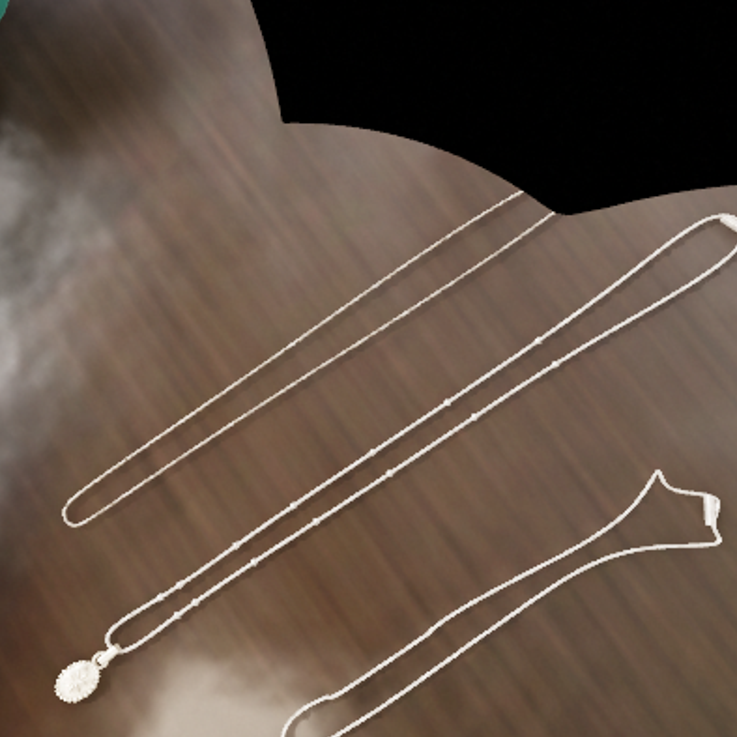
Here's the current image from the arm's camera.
Query: So how far away from us is the spot at (698, 8) in this picture?
Result: 1.7 centimetres
Query: Quick one: the silver beaded necklace seen at (70, 681) or the spot at (635, 57), which is farther out from the camera?
(A) the spot at (635, 57)
(B) the silver beaded necklace seen at (70, 681)
Result: (B)
Query: what is distance of the spot at (722, 83) to the camera
Result: 1.6 centimetres
Query: I'm trying to figure out if the spot at (444, 143) or the spot at (373, 483) is closer to the camera. Which?
(A) the spot at (444, 143)
(B) the spot at (373, 483)
Result: (A)
Query: If you measured from the camera, would the spot at (625, 184) or the spot at (214, 436) be closer?
(A) the spot at (625, 184)
(B) the spot at (214, 436)
Result: (A)
Query: dist the silver beaded necklace seen at (70, 681) to the spot at (373, 483)?
(A) 37.1 centimetres
(B) 21.7 centimetres
(C) 7.4 centimetres
(D) 12.7 centimetres
Result: (D)
